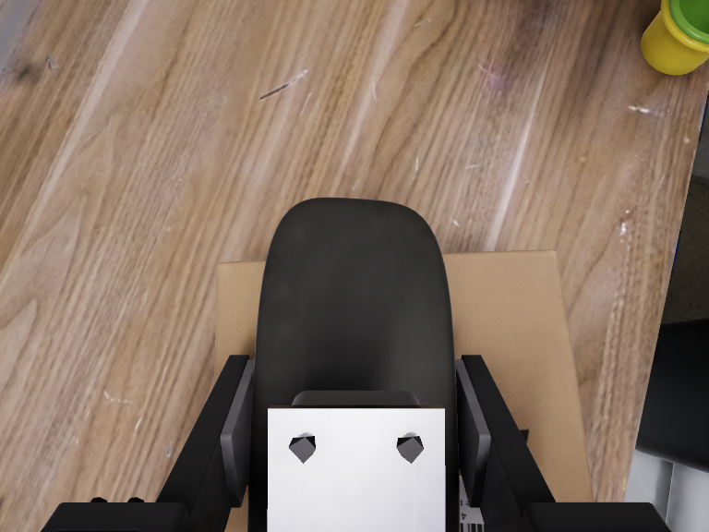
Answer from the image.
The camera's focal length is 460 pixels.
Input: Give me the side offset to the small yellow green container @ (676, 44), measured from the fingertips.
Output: Measured left/right from the fingertips, the small yellow green container @ (676, 44) sits 20.2cm right.
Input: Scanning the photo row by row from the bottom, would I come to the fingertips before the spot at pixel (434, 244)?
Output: Yes.
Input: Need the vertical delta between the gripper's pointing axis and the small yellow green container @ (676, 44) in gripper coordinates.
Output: In the gripper frame, the vertical correction needed to align with the small yellow green container @ (676, 44) is 11.6cm up.
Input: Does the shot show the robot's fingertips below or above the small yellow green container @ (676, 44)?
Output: In the shot, the robot's fingertips are below the small yellow green container @ (676, 44).
